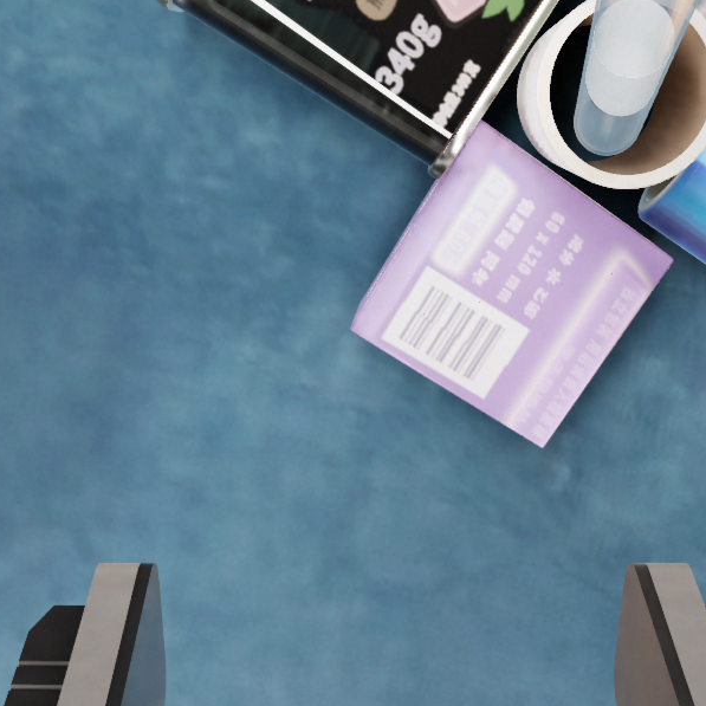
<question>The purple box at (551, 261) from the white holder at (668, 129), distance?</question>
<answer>4.8 centimeters</answer>
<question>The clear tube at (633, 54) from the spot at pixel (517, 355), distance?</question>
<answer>12.3 centimeters</answer>
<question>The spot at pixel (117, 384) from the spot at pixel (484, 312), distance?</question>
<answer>12.9 centimeters</answer>
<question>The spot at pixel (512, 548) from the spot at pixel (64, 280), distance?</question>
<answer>17.1 centimeters</answer>
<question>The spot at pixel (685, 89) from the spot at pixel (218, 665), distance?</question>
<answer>24.4 centimeters</answer>
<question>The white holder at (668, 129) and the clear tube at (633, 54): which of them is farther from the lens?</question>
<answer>The white holder</answer>
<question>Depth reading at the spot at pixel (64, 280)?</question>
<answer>45.7 centimeters</answer>
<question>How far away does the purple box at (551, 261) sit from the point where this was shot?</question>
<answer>40.4 centimeters</answer>
